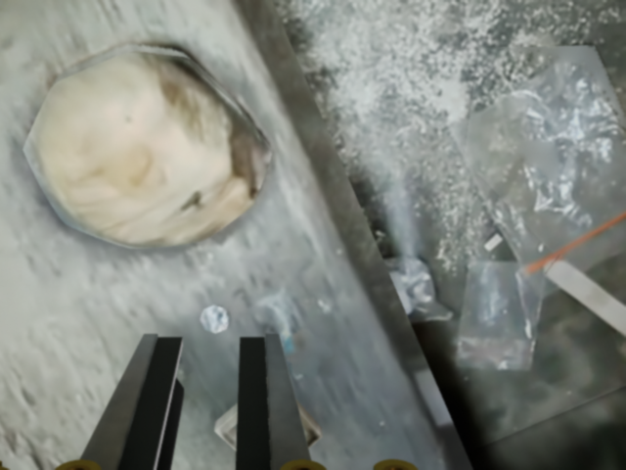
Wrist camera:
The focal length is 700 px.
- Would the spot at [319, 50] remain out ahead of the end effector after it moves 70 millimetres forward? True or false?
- True
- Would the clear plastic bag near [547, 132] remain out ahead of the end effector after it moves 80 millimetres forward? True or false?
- True
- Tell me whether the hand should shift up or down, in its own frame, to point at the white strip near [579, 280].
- Down
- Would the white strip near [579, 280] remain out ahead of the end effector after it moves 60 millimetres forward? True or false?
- True
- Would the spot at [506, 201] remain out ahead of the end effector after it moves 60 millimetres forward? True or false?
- True
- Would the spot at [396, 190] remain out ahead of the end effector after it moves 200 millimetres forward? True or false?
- False
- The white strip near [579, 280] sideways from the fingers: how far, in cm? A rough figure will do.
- Right 17 centimetres
